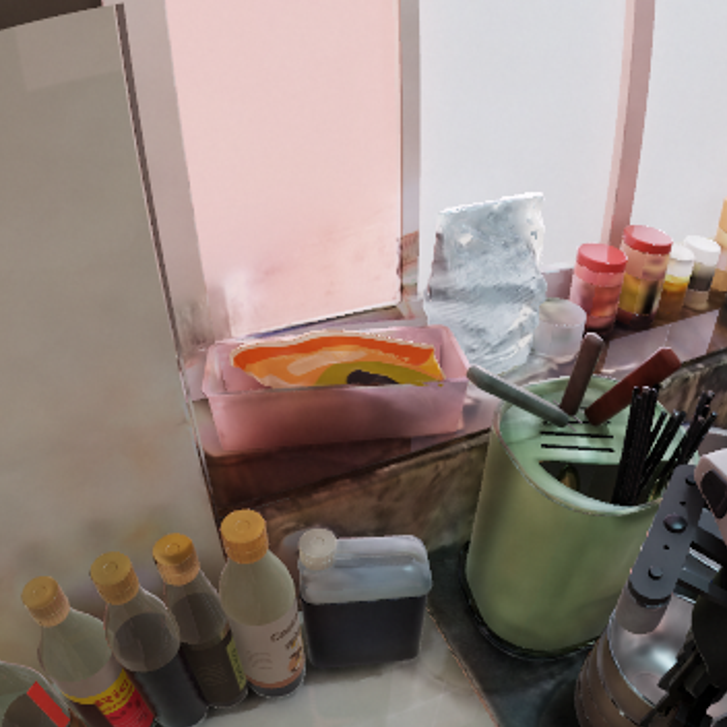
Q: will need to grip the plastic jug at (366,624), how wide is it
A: 11.3 centimeters
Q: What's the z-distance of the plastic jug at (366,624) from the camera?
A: 55.5 centimeters
